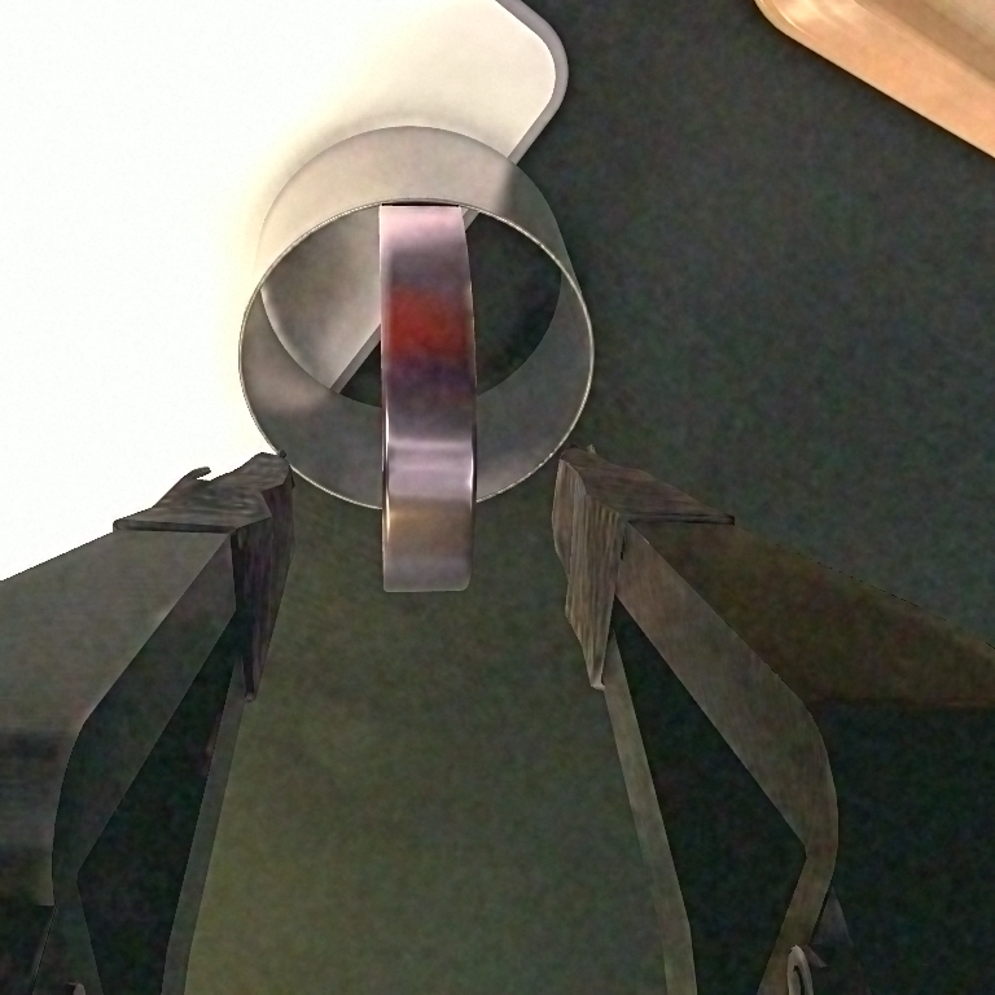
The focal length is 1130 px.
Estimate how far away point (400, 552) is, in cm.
14.5
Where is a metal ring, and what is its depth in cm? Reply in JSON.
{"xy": [438, 443], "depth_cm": 13.8}
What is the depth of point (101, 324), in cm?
20.5
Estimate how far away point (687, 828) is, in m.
0.11
